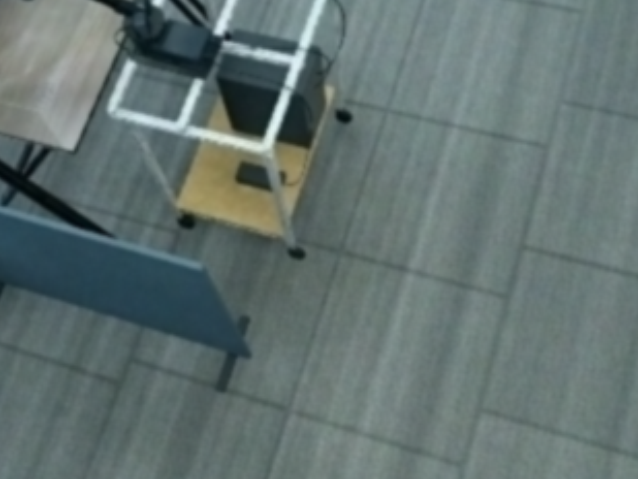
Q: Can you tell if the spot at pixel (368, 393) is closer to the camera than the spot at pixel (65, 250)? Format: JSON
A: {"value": false}
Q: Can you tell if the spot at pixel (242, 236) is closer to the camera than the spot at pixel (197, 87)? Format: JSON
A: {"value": false}
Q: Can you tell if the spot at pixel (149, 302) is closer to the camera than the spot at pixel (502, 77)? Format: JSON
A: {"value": true}
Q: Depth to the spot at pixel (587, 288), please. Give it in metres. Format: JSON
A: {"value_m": 2.53}
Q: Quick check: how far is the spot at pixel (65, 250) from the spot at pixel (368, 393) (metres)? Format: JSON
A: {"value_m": 0.97}
